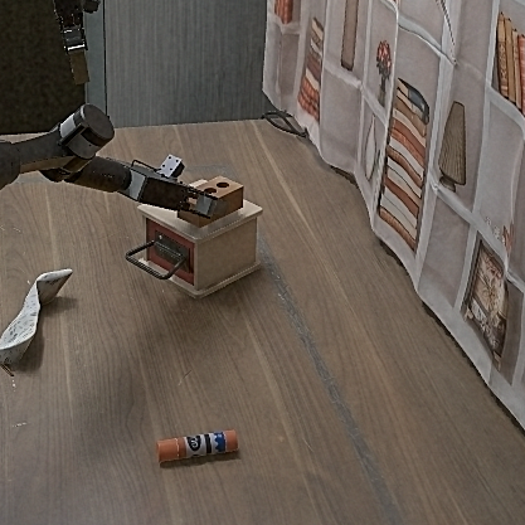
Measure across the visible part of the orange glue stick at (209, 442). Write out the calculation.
True span ≈ 7.8 cm
Endpoints: (177, 448), (236, 439)
Span in the image = √((236 - 177)² + (448 - 439)²) = 60 px
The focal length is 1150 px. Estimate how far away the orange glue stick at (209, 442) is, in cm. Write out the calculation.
Distance from the camera = focal length × true span / span in the image = 1150 × 7.8 / 60 = 149.5 cm
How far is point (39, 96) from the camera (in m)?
3.644
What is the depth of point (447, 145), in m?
1.719
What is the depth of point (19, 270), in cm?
190.8
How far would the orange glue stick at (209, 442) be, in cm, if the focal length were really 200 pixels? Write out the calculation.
Distance from the camera = focal length × true span / span in the image = 200 × 7.8 / 60 = 26.0 cm
